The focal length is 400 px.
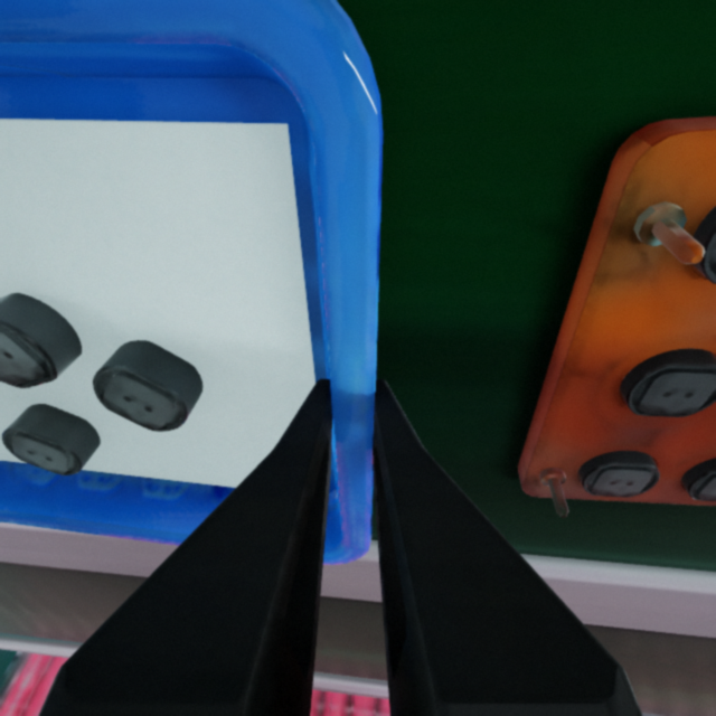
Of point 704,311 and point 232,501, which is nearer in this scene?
point 232,501

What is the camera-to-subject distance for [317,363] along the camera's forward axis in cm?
12.1

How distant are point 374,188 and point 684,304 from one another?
0.10 metres

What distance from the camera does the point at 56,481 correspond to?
0.18 meters

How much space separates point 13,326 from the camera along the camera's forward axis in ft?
0.35

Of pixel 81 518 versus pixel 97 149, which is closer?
pixel 97 149

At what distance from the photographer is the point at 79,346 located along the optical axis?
123mm

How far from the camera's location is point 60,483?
0.579 ft

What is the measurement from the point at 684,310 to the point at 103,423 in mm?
196

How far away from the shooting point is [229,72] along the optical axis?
72 millimetres

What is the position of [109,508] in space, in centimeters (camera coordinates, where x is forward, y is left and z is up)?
(17.0, 10.5, -6.3)

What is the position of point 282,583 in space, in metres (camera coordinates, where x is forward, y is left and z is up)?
(0.051, 0.010, -0.029)

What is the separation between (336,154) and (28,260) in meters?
0.10

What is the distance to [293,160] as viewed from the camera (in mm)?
84

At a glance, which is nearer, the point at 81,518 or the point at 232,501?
the point at 232,501

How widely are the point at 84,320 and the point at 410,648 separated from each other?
12.0 centimetres

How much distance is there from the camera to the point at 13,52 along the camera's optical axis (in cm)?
6.3

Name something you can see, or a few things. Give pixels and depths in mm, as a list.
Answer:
- grey component (153,385): 114 mm
